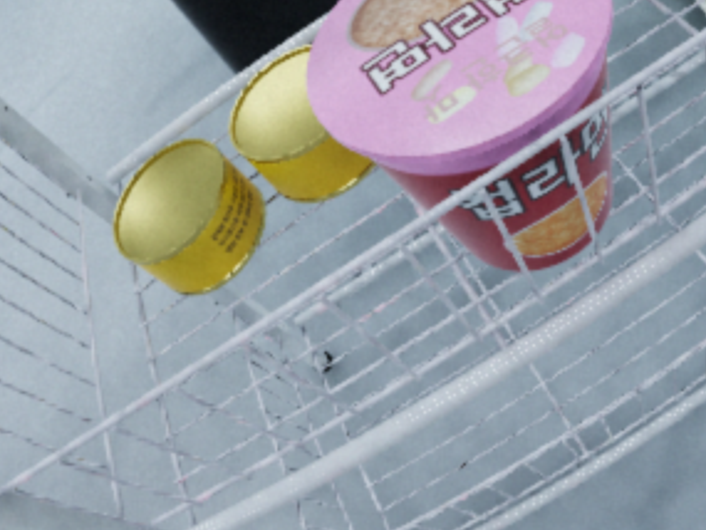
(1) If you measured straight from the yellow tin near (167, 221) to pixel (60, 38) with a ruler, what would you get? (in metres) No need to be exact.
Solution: 1.42 m
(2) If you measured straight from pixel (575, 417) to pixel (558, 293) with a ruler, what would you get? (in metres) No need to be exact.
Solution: 0.12 m
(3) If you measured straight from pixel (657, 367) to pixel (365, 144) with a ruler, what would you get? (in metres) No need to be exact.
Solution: 0.44 m
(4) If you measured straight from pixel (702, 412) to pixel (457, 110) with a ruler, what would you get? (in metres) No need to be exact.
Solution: 0.43 m
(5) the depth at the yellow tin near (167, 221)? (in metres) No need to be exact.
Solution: 0.33 m
